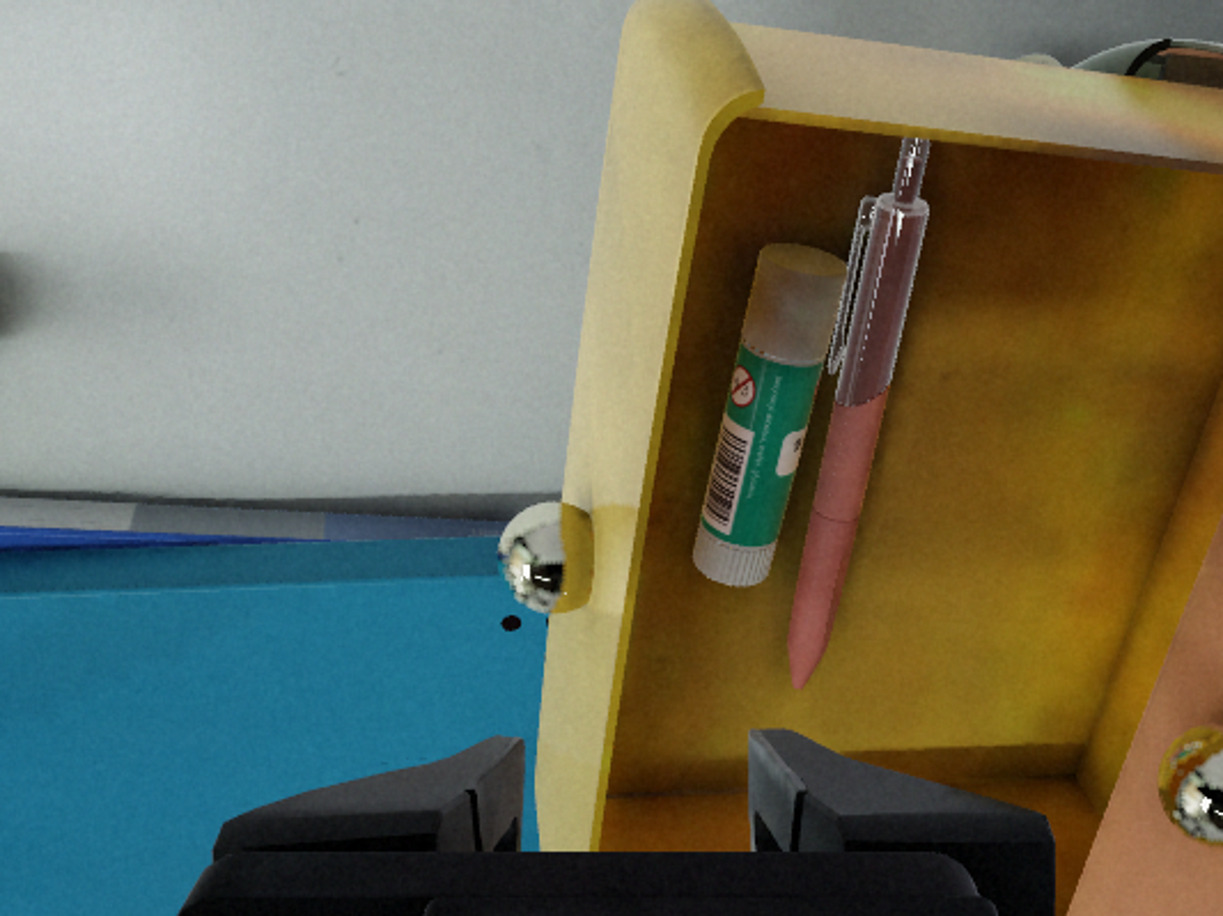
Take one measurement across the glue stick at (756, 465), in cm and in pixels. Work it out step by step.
True size: about 1.9 cm
Opposite edges: (713, 455), (793, 475)
Apparent size = sqrt((793 - 713)^2 + (475 - 455)^2) = 82 px
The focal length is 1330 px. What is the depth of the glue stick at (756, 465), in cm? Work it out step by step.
Depth = focal length * true size / apparent size = 1330 * 1.9 / 82 = 30.8 cm
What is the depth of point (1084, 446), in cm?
33.8
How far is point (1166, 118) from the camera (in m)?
0.25
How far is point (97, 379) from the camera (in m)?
0.39
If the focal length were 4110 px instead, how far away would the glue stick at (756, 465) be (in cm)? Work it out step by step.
Depth = focal length * true size / apparent size = 4110 * 1.9 / 82 = 95.2 cm
